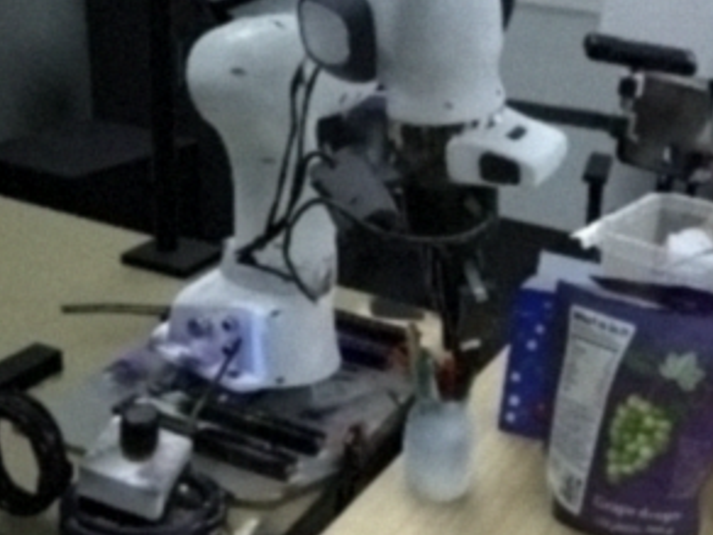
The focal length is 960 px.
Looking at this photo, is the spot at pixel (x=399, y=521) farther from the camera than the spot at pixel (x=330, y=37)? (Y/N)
Y
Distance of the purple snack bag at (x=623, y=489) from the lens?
~793 millimetres
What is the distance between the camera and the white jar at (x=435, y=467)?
~843 millimetres
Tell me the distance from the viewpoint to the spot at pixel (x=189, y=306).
~1097 millimetres
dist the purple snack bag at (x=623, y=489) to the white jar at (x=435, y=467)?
~164 millimetres
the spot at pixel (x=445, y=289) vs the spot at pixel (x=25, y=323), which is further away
the spot at pixel (x=25, y=323)
